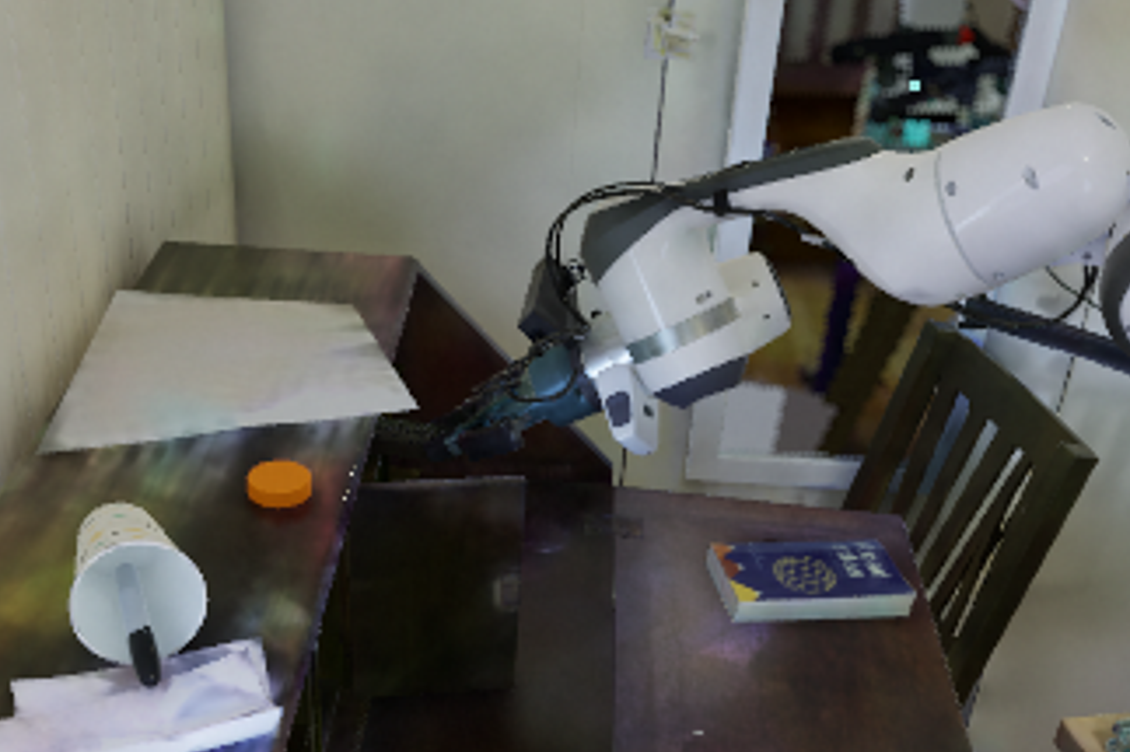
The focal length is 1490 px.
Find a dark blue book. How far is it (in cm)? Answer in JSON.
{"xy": [820, 589], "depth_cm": 151.6}
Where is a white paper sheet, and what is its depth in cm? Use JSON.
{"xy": [120, 386], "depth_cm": 132.2}
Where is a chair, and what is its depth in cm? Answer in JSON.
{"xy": [1037, 435], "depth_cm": 179.7}
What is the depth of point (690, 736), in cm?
135.6
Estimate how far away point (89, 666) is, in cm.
100.1
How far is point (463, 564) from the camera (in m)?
1.306
